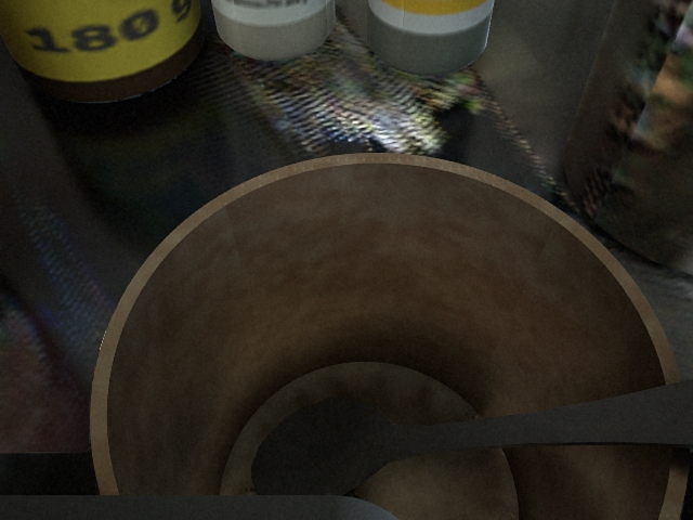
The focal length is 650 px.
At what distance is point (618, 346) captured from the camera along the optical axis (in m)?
0.098

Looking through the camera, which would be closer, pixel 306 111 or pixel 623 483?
pixel 623 483

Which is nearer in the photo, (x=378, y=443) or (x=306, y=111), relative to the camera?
(x=378, y=443)

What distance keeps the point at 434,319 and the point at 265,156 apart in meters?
0.094

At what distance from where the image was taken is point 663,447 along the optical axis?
0.083 metres

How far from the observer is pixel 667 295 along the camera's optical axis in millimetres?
174

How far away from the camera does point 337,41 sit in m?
0.243

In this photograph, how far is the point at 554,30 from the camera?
24.6cm

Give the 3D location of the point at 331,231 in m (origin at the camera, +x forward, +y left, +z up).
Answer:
(0.120, 0.003, 0.005)

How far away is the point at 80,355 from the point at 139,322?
0.268 ft

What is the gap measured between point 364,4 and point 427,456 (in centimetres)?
18.4

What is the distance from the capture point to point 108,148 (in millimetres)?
211

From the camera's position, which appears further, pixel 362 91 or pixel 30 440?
pixel 362 91

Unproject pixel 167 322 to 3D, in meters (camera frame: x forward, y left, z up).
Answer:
(0.103, 0.028, -0.010)

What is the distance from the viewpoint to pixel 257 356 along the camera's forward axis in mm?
137

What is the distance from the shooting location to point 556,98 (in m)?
0.222

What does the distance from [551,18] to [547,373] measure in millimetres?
178

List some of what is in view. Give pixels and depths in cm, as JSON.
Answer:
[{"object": "metal spoon", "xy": [297, 456], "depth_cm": 13.7}]
